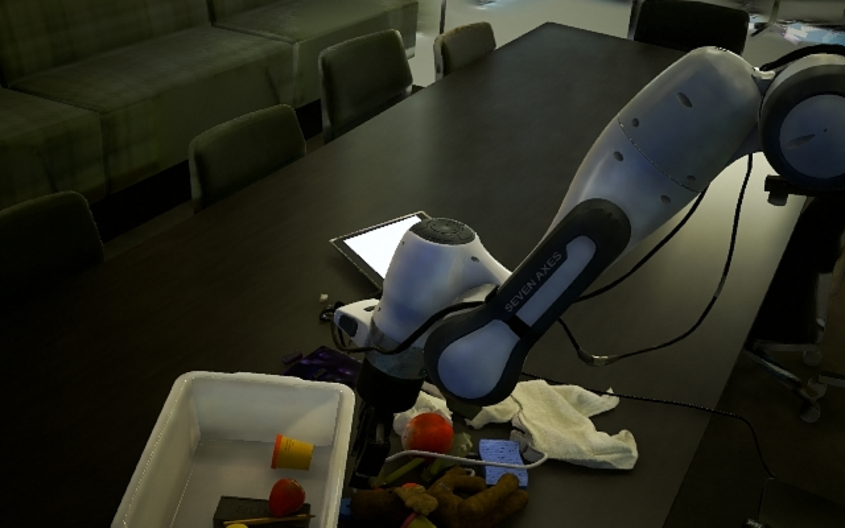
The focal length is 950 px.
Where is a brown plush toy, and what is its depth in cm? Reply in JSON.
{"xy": [473, 514], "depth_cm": 127.8}
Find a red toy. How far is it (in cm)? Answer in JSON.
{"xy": [285, 500], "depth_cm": 126.5}
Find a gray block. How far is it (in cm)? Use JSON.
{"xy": [259, 510], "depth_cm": 128.9}
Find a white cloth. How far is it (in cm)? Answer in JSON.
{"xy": [532, 404], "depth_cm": 155.9}
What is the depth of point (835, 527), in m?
1.23
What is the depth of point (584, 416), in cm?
155.0
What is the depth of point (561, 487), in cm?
141.9
